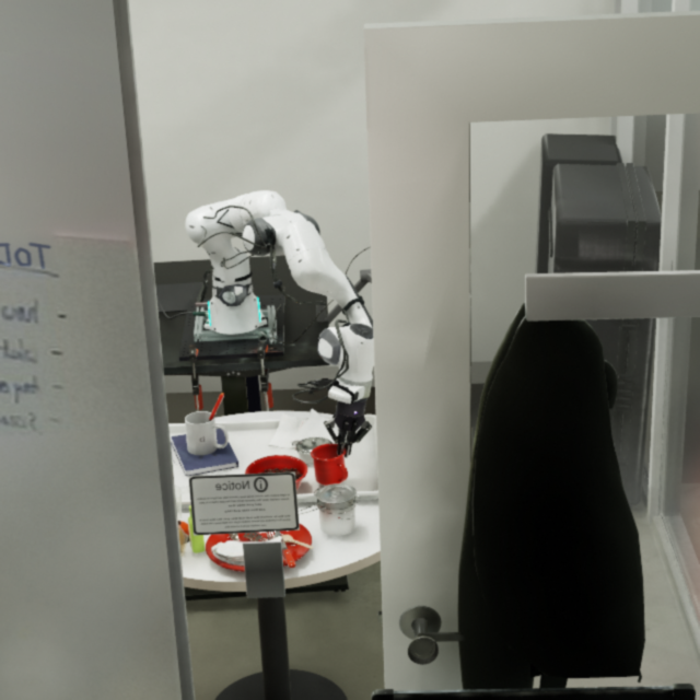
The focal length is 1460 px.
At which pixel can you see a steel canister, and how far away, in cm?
[335, 521], 357.1 cm

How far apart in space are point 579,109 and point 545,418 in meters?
0.526

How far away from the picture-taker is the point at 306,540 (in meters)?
3.539

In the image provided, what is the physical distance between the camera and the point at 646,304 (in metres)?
2.409

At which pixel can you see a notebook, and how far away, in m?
(202, 466), 3.903 m

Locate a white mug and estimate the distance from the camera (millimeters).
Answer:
(201,438), 3938 millimeters

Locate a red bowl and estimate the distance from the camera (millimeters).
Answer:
[267,464], 3848 millimeters

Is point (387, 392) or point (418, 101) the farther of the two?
point (387, 392)

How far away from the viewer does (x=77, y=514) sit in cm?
259.9

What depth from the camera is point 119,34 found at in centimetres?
225.1

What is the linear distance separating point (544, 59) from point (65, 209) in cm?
81.2

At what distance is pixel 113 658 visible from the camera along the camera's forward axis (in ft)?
8.934

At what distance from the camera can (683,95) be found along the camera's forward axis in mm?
2374

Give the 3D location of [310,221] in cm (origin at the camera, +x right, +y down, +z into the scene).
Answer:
(-10.9, -35.0, 397.0)

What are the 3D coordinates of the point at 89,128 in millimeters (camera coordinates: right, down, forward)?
(-414, -352, 2313)

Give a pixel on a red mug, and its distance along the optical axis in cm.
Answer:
(327,453), 382.5 cm

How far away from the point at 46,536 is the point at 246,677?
5.878ft

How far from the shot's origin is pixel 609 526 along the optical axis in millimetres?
2586

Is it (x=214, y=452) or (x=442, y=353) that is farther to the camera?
(x=214, y=452)

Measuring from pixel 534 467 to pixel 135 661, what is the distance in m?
0.834

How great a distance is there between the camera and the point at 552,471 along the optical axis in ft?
8.371

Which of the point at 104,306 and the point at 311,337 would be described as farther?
the point at 311,337
